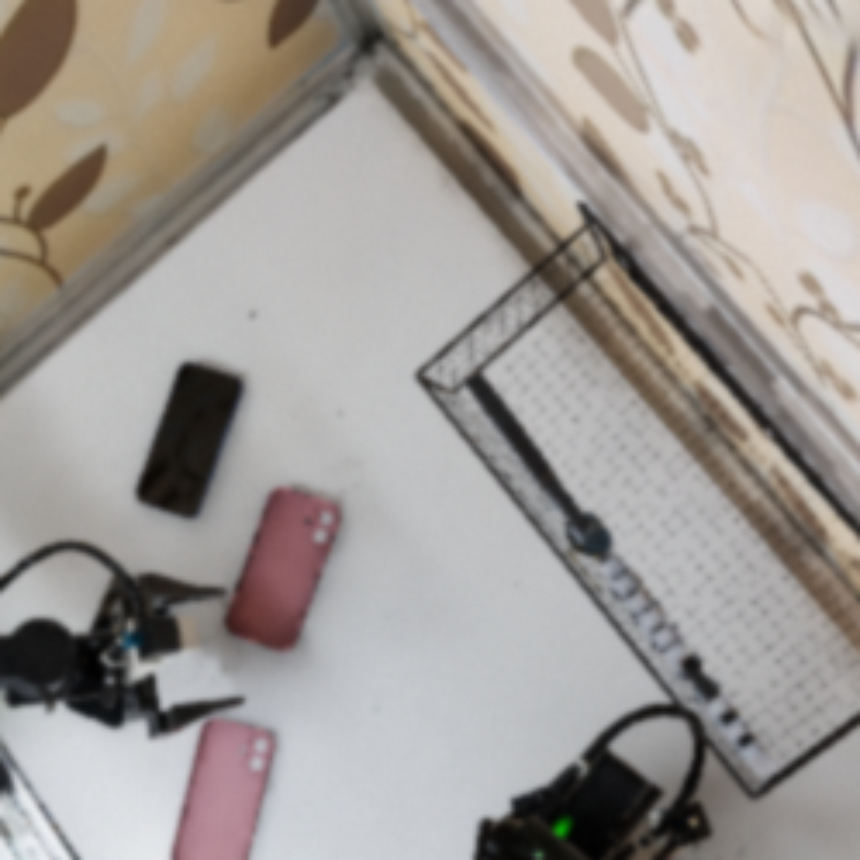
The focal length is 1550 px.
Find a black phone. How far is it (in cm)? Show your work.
Location: (198, 447)
Opposite edges: (164, 511), (214, 370)
Apparent span = √((214 − 164)² + (511 − 370)²) = 150 px
Actual span ≈ 14.6 cm
Depth = focal length × actual span / apparent span = 1550 × 14.6 / 150 = 150.9 cm
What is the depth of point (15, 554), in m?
1.567
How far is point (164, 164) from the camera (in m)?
1.561
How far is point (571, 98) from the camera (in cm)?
97.9
